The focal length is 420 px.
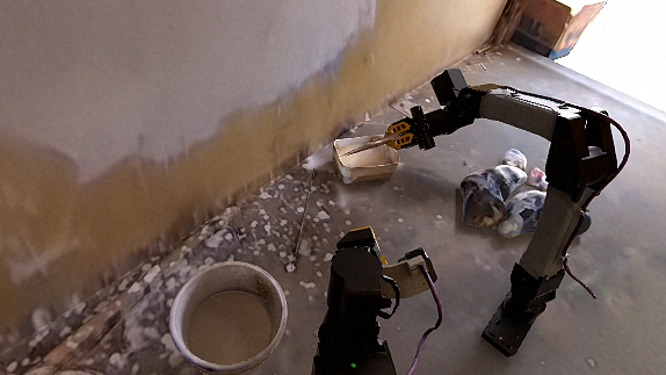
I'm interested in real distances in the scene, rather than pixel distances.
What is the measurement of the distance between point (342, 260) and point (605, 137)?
1.693 feet

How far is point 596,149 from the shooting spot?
71.2 centimetres

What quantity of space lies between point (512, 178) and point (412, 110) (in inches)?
16.71

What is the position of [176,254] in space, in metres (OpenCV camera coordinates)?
(-0.338, 0.146, 0.886)

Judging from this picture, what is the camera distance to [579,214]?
738mm

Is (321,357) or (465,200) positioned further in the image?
(465,200)

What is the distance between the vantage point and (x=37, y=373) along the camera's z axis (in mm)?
693

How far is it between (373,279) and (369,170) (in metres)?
0.686

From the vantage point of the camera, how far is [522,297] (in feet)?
2.762

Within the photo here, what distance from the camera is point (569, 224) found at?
0.751m

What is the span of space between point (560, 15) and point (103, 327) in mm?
1955

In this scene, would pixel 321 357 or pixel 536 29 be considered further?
pixel 536 29

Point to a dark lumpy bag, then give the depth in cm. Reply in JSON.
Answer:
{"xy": [477, 185], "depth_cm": 113.3}

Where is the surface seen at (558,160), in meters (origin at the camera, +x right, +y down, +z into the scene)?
(0.371, -0.044, 0.703)

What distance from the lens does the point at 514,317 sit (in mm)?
900

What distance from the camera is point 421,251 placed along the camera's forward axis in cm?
55.4

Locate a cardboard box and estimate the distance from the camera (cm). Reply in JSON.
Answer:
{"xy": [562, 23], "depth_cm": 176.6}

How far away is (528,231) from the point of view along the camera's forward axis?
1.109m

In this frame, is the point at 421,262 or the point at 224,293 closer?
the point at 421,262

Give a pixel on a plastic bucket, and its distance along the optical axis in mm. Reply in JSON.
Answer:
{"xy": [240, 317], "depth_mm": 730}
